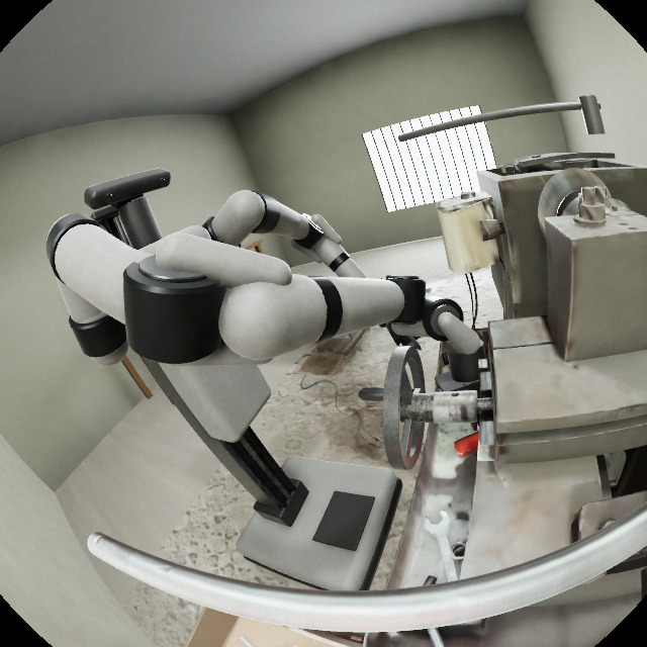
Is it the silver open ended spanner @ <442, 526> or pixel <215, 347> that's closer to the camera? Pixel <215, 347>
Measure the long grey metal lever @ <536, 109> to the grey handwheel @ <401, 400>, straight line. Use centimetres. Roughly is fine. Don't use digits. Fifty centimetres
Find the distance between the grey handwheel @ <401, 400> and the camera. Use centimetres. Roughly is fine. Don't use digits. Twenty-nine centimetres
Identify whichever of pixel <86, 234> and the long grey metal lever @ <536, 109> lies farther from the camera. The long grey metal lever @ <536, 109>
